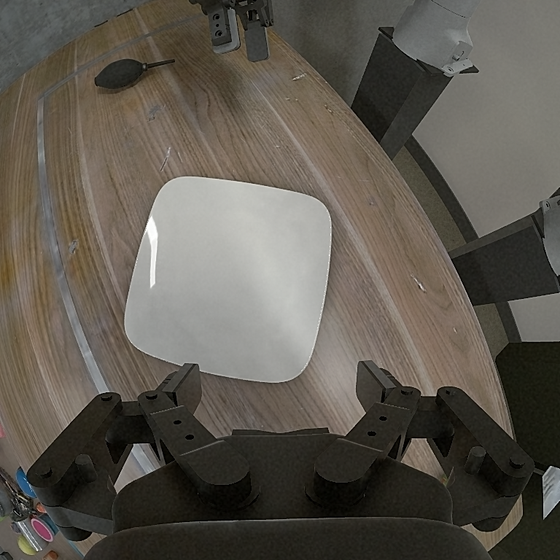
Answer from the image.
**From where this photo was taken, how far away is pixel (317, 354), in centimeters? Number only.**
29.2

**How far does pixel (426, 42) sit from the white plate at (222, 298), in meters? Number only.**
0.593

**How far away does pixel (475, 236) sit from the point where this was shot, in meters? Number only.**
1.186

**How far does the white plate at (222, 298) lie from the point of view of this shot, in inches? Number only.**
11.5

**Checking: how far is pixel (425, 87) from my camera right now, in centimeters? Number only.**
45.0

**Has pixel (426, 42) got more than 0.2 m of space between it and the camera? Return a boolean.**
True

